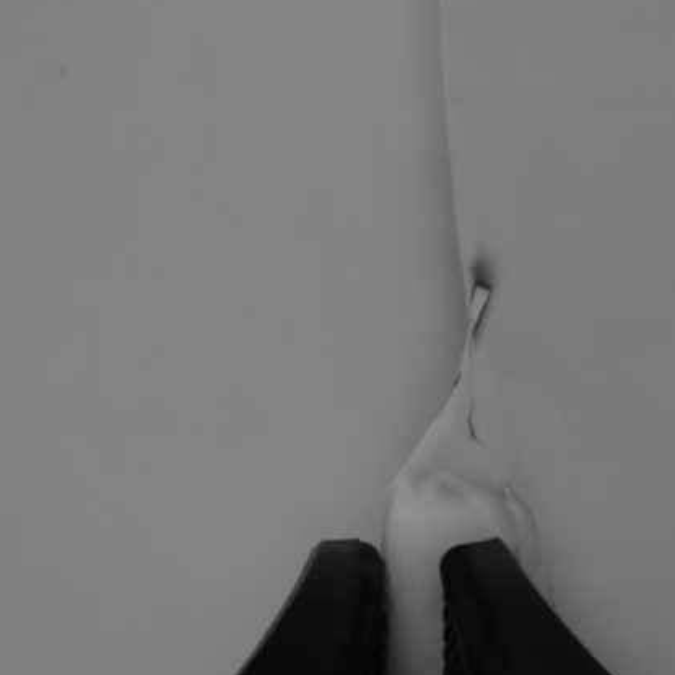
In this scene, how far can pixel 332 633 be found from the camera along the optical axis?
9.8 centimetres

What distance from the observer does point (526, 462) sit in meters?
0.120

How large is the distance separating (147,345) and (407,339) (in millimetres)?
48

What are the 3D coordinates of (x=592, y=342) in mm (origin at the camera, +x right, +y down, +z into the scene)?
(25, 0, 116)

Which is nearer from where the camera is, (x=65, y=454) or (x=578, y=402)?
(x=578, y=402)

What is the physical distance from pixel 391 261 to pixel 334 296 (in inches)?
0.42

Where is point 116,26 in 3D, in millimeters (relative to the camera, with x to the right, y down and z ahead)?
(-34, -48, 187)

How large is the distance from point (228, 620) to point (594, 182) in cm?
10.1

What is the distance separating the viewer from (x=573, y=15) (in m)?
0.110

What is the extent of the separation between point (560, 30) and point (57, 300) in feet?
0.372

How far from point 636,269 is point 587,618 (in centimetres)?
3.7

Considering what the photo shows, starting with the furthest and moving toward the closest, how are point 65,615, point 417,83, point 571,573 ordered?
point 65,615, point 417,83, point 571,573

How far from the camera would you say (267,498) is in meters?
0.178

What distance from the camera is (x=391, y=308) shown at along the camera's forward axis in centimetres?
16.3

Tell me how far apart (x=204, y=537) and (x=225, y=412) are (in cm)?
2.0

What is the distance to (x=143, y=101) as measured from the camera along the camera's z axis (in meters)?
0.185

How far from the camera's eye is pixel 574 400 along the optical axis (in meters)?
0.118

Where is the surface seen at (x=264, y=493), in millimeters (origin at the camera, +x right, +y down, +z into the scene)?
(-11, 23, 178)

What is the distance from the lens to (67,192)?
0.643ft

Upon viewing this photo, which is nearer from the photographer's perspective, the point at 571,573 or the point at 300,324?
the point at 571,573

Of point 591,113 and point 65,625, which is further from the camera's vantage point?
point 65,625

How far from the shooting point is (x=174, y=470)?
0.187 m

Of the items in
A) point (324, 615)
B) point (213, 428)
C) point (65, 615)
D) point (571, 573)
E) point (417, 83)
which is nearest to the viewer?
point (324, 615)
